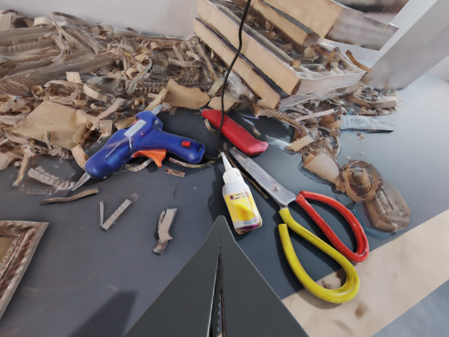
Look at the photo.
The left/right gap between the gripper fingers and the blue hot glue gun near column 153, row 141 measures 8.7 centimetres left.
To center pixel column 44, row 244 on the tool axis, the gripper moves 16.5 centimetres left and 4.1 centimetres down.
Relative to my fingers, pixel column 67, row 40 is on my left.
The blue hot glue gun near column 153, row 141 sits 18.4 centimetres from the camera.
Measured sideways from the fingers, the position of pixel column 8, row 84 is 28.8 centimetres left.
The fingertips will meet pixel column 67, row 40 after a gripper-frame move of 27.3 centimetres left, 17.8 centimetres up and 24.8 centimetres forward.
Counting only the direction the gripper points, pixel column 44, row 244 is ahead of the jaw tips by 1.5 centimetres.
